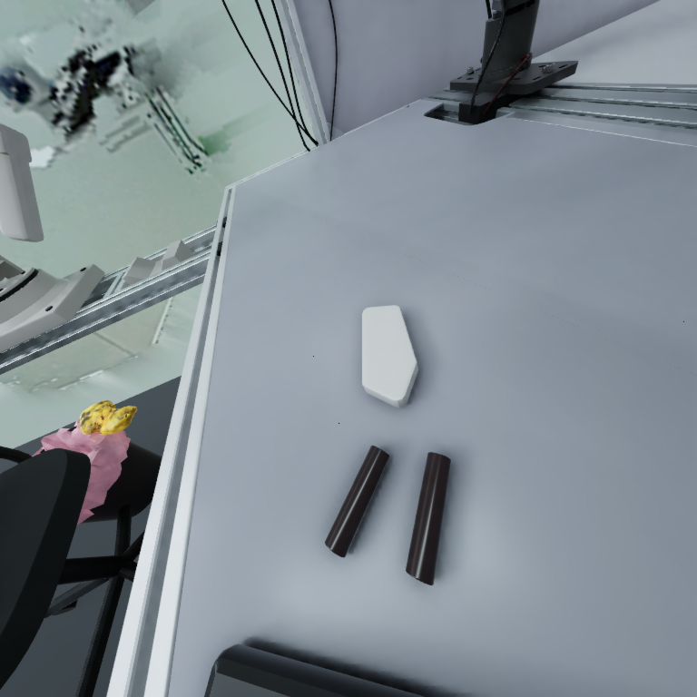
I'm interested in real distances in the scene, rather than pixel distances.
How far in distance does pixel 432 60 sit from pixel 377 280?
599 mm

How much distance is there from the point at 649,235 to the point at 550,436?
0.156 meters

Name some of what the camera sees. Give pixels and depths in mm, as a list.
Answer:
- white block [384, 328]: 157 mm

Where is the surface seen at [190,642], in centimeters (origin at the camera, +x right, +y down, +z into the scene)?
(-6.6, 12.3, 10.1)

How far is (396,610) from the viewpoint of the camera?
0.090 meters

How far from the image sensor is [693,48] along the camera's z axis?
1.036ft

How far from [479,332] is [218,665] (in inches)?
7.25

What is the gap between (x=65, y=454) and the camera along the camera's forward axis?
627 mm

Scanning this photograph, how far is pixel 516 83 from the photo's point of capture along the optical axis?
326 mm

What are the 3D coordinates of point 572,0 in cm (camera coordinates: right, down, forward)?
(42.4, -66.0, 46.0)

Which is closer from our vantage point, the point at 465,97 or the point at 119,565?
the point at 465,97

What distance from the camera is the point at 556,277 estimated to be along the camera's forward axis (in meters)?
0.155

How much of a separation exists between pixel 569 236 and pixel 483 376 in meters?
0.133

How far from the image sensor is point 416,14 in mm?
433

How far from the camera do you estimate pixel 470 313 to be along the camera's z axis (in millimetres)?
158

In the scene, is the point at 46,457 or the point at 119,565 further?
the point at 119,565

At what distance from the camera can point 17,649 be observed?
0.425m
